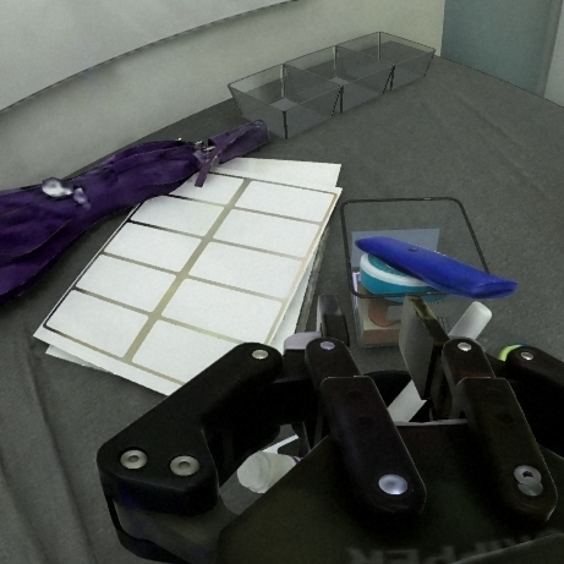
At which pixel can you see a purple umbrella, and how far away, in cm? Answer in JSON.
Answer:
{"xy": [17, 250], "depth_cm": 37.7}

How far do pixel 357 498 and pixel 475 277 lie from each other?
0.781 ft

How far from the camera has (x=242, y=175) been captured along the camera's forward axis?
513 millimetres

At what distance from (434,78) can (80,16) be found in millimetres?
549

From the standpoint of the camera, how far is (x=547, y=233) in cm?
42.3

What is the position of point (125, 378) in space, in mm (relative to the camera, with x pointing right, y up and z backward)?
(-128, -79, -354)

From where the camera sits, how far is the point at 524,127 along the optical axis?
564mm

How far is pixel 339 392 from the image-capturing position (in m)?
0.095

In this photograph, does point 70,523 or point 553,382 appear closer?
point 553,382

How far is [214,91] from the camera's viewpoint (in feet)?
2.102

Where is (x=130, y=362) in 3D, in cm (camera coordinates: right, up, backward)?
(-12.4, -6.6, -35.7)

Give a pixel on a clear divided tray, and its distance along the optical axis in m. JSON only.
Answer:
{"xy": [363, 63], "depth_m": 0.636}

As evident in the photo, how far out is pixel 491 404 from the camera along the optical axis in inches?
3.52

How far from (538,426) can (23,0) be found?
58.3 centimetres

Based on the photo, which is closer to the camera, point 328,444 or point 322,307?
point 328,444

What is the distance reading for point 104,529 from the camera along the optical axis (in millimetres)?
272

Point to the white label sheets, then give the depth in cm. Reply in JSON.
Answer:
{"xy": [244, 239], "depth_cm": 44.2}

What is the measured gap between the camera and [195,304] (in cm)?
39.3

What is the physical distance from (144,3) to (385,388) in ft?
1.762

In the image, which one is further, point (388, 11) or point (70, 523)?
point (388, 11)
